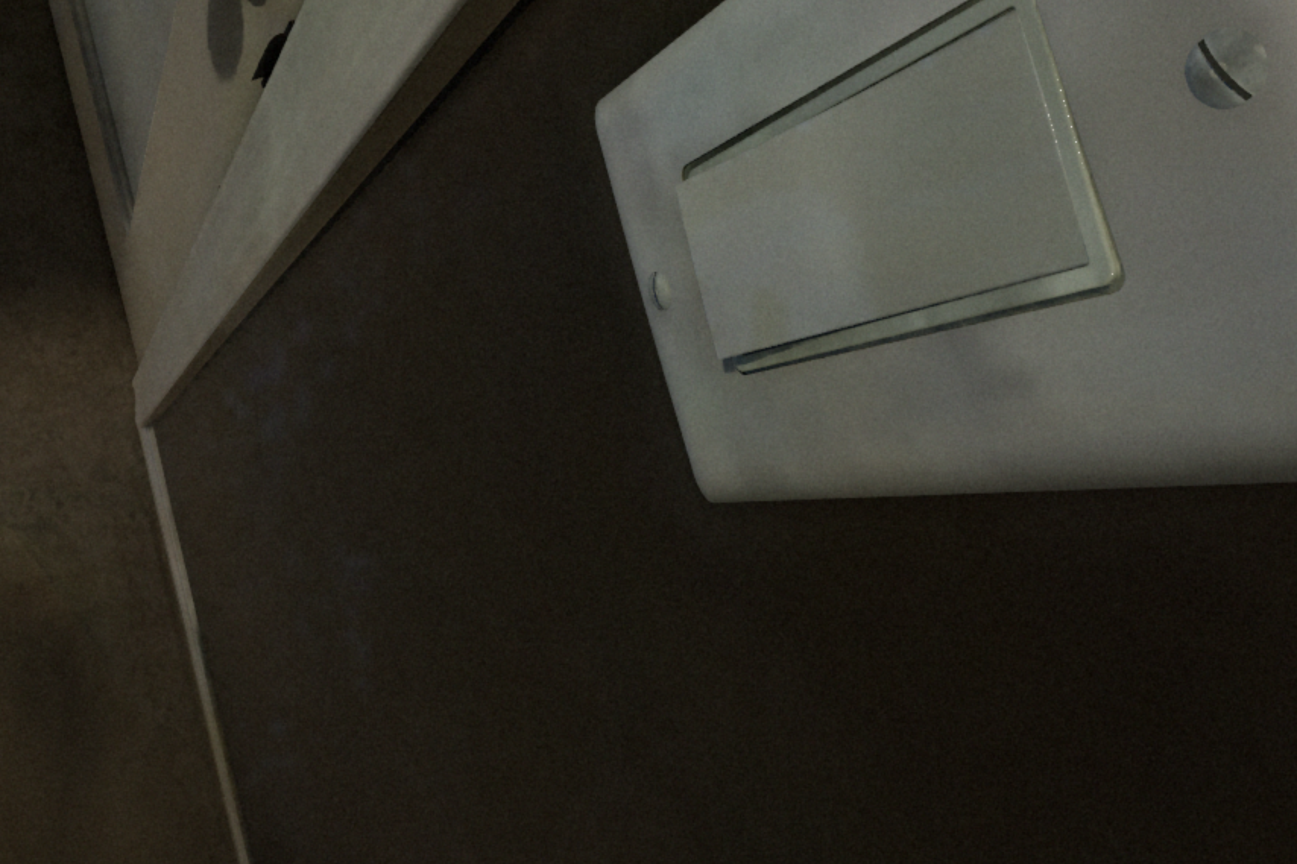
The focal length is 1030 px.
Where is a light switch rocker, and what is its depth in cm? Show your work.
Position in the image: (823, 242)
Edges: (848, 98), (903, 311)
Apparent size = sqrt((903 - 848)**2 + (311 - 98)**2) = 220 px
True size ~ 2.7 cm
Distance = focal length * true size / apparent size = 1030 * 2.7 / 220 = 12.6 cm
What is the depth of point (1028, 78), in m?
0.106
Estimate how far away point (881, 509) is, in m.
0.146
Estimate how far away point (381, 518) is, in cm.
37.8
